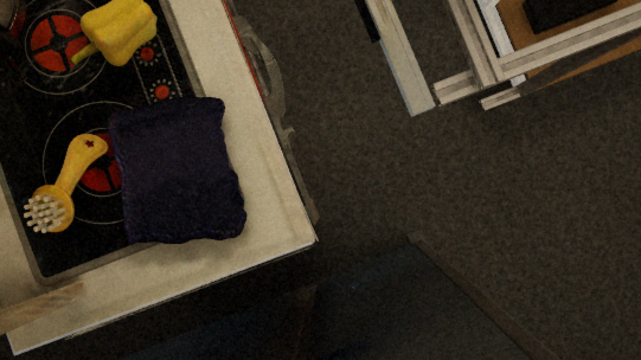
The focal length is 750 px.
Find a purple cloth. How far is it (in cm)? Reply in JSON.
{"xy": [156, 140], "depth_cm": 63.5}
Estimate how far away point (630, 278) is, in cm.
130.7
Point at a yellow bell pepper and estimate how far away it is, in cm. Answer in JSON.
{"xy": [115, 23], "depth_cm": 61.9}
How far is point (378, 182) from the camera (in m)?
1.330
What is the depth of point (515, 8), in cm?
125.4
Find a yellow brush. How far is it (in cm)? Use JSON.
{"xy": [44, 210], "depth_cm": 64.3}
